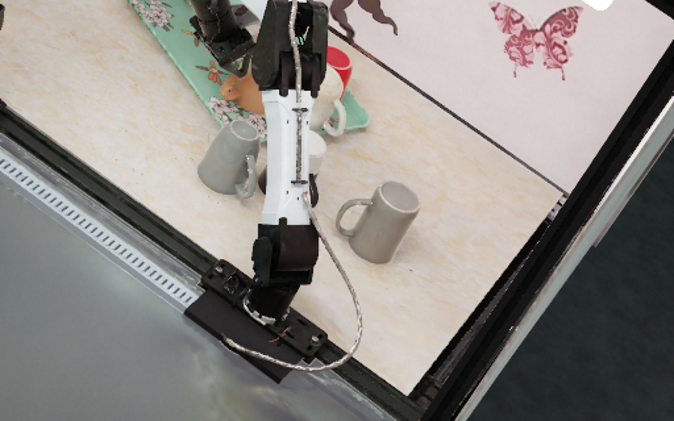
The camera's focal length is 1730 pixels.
Operator: How far from the camera would you say the gray mug located at <377, 217> is? No need to be exact. Tell me briefly.
Robot: It's about 2.7 m away.
Operator: How far away from the viewer does the spot at <153, 192> sit? No need to be exact. Tell me briefly.
Robot: 2.7 m, roughly.
Operator: depth from camera for the spot at <170, 169>
No need to be exact. Tell me briefly.
Robot: Close to 2.7 m.
